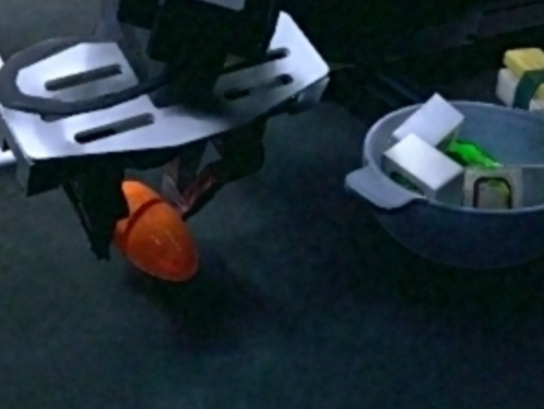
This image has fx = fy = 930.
viewer distance to the orange carrot at (x=174, y=260): 44 centimeters
pixel (x=150, y=347) observed depth: 45 centimeters
est. distance the orange carrot at (x=174, y=260) to the omelette sushi at (x=506, y=89): 33 centimeters
closest to lens, the omelette sushi at (x=506, y=89) or pixel (x=100, y=282): pixel (x=100, y=282)
pixel (x=337, y=241) depth from viewpoint: 53 centimeters
pixel (x=432, y=117) camera range: 52 centimeters
